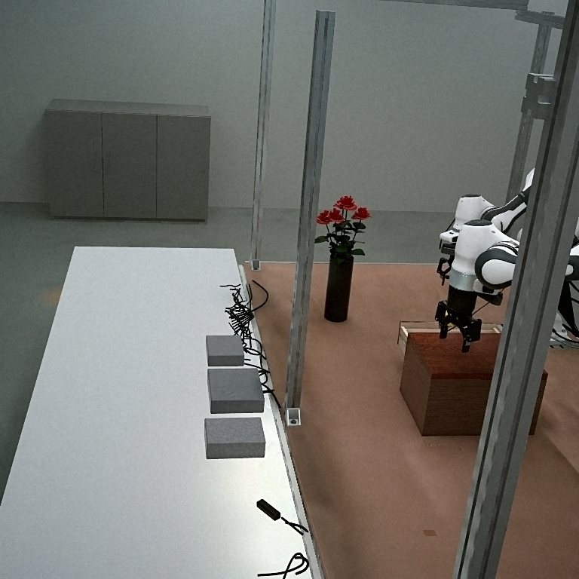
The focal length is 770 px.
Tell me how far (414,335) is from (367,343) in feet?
1.334

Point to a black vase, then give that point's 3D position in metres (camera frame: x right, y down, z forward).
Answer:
(334, 314), at (0.168, 0.092, 2.894)

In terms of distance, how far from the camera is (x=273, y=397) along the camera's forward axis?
240.6 cm

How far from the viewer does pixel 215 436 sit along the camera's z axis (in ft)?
6.881

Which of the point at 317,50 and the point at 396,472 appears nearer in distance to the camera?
the point at 317,50

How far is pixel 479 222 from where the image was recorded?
6.411 ft

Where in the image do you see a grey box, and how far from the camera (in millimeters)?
[249, 435], 2115 millimeters

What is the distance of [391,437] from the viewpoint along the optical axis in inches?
87.90

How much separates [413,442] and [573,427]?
1.734 feet

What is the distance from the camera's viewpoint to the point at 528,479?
6.880 feet

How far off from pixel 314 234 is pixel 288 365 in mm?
413

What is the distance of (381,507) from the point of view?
1.945 m

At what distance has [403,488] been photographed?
201.9 centimetres

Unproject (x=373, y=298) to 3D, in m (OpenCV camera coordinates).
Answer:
(0.342, 0.035, 3.150)

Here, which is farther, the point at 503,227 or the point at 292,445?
the point at 503,227

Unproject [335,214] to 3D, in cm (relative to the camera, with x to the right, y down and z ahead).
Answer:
(16.3, -26.8, 276.9)

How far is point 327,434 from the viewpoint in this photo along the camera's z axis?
222.3 centimetres

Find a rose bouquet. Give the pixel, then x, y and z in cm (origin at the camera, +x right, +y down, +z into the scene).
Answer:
[341, 250], at (18.7, -14.1, 280.9)

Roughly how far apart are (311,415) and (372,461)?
26.8cm

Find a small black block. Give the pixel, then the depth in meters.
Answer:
(267, 509), 1.893 meters

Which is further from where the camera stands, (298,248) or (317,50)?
(298,248)
